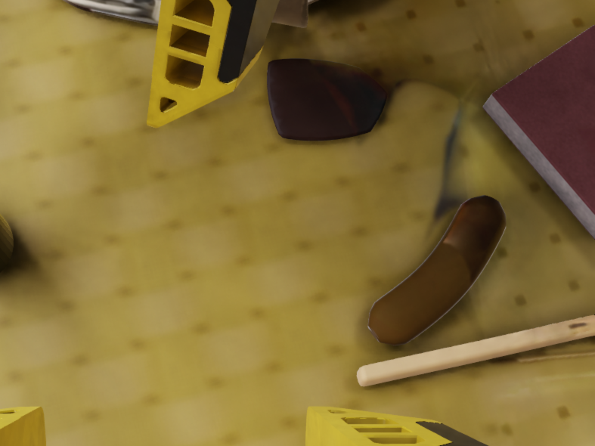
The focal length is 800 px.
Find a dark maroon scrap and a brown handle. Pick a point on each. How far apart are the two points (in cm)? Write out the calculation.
Dark maroon scrap: pixel (320, 93), depth ≈ 33.7 cm
Brown handle: pixel (425, 301), depth ≈ 30.5 cm
Offset in the image plane ≈ 9.3 cm
Depth offset = 33.7 − 30.5 = 3.2 cm
Straight-line distance = √(offset in the image plane² + depth offset²) = √(9.3² + 3.2²) = 9.8 cm
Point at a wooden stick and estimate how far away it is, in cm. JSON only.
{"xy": [473, 348], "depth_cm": 30.3}
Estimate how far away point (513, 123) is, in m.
0.325
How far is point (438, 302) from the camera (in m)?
0.306
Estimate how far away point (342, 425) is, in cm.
17.5
